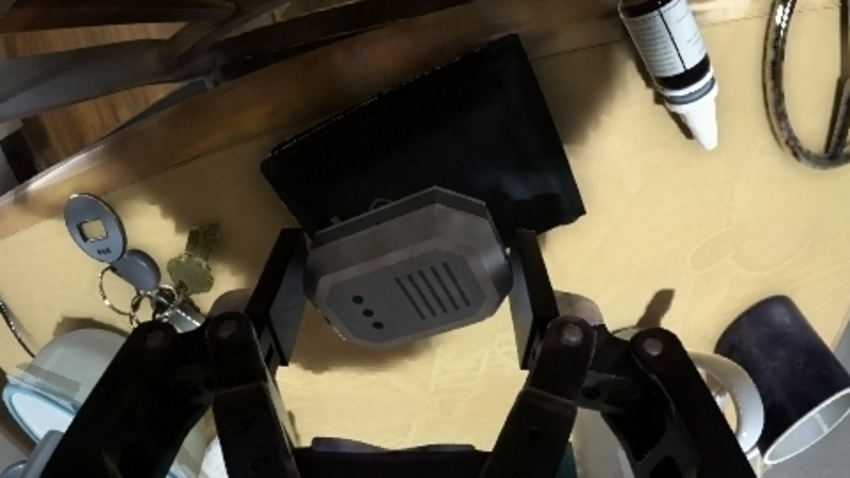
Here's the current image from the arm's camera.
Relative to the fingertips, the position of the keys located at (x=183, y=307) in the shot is lower.
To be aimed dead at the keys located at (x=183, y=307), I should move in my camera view down.
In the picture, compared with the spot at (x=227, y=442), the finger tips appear higher.
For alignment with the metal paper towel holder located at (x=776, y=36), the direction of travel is right.
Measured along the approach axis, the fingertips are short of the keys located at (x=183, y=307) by 5 cm.
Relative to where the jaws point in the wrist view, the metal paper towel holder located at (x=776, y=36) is 7 cm up.
